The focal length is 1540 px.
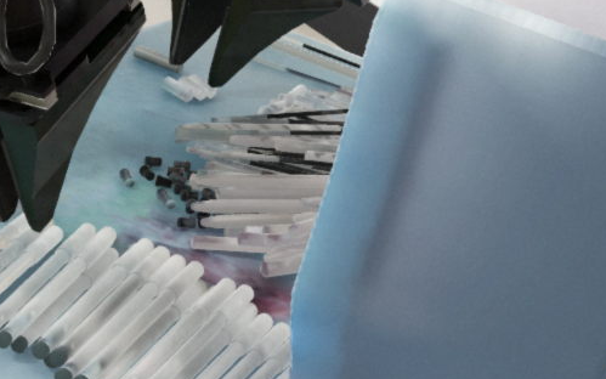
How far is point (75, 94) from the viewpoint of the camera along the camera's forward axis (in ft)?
2.415

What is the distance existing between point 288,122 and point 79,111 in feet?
1.224

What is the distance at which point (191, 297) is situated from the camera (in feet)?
2.855

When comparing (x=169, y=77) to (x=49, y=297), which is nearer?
(x=49, y=297)

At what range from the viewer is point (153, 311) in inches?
32.62

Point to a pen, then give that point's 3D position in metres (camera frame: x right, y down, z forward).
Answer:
[264,378], at (-0.021, 0.100, 0.812)

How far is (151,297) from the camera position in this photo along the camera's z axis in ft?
2.780

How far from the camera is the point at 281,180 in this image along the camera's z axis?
3.252ft

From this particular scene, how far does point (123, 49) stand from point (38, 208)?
0.090 m

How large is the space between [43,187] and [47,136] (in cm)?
4.2

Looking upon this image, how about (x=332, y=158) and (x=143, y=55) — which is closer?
(x=332, y=158)

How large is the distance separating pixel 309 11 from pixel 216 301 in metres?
0.361

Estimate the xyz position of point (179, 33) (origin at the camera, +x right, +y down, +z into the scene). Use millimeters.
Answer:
(-94, -118, 1165)

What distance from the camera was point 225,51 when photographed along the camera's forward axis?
1.131m

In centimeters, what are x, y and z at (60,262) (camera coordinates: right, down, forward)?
(-13.8, 4.2, 86.9)

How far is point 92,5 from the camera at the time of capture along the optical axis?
29.04 inches

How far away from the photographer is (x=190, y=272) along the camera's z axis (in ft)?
2.877
